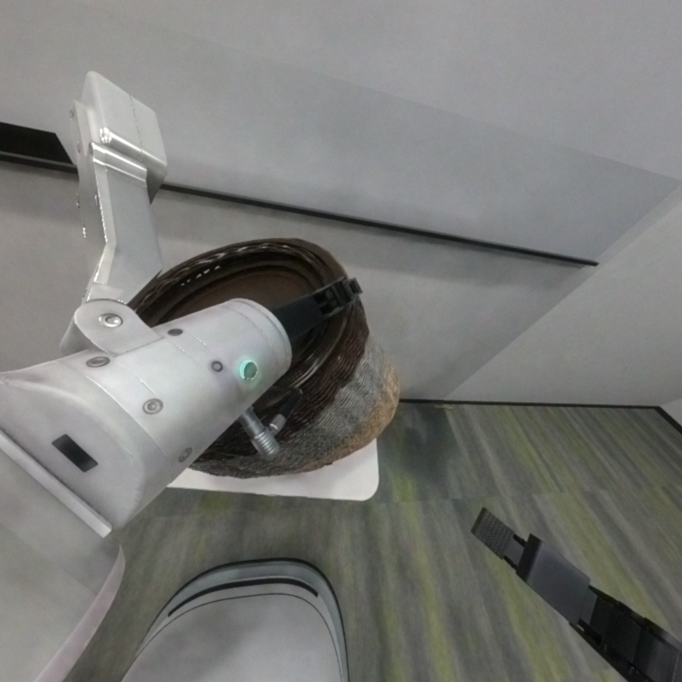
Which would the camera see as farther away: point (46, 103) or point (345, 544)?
point (345, 544)
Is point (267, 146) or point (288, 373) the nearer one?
point (288, 373)
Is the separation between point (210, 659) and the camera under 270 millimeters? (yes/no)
No
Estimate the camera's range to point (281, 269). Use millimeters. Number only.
340
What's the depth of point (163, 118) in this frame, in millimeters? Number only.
365
